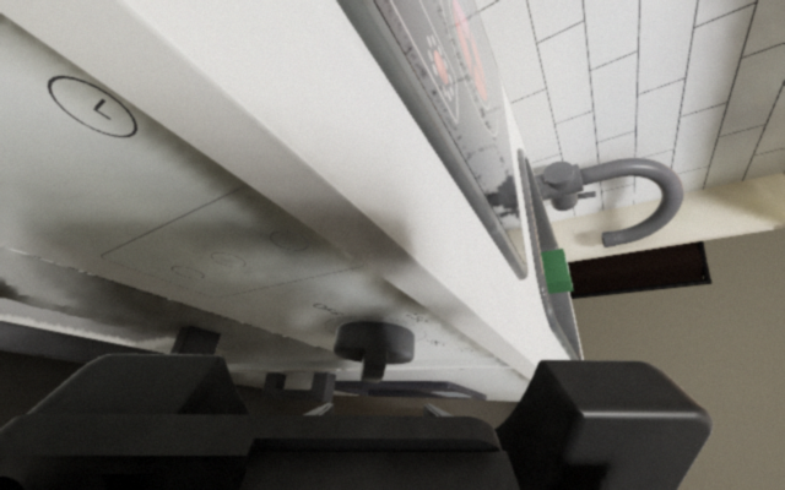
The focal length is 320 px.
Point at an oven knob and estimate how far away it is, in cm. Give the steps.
Location: (379, 336)
Opposite edges: (333, 352), (414, 352)
Size in pixels = 414 - 333 = 81 px
Actual size ≈ 3.8 cm
Distance from the camera = focal length · actual size / size in pixels = 320 · 3.8 / 81 = 15.0 cm
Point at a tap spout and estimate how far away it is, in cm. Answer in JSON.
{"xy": [618, 167], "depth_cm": 35.1}
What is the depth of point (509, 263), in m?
0.156
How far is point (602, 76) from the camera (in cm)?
30.2
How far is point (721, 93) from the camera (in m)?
0.307
